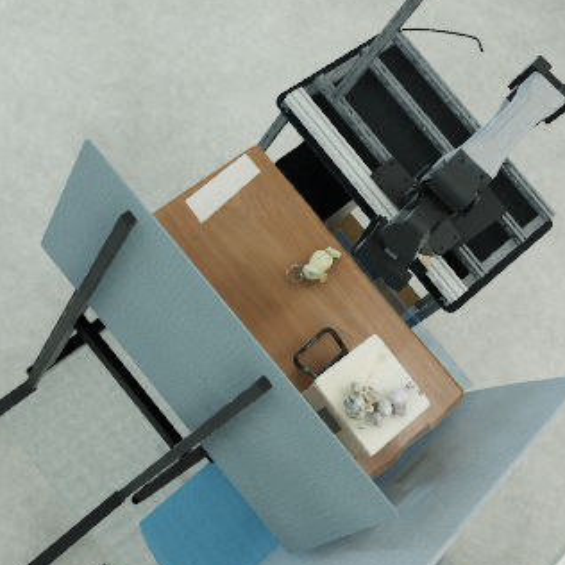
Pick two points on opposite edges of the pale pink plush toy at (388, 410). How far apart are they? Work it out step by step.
Real size ≈ 7.3 cm
Endpoints: (374, 425), (406, 393)
Apparent size = √((406 - 374)² + (425 - 393)²) = 45 px
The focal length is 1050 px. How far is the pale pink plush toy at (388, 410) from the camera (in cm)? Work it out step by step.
Distance from the camera = focal length × real size / apparent size = 1050 × 7.3 / 45 = 170.3 cm
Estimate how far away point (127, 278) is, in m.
1.649
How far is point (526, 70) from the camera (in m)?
1.608
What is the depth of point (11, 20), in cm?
264.1
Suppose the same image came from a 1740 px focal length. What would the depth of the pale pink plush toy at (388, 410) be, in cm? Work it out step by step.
Distance from the camera = focal length × real size / apparent size = 1740 × 7.3 / 45 = 282.3 cm
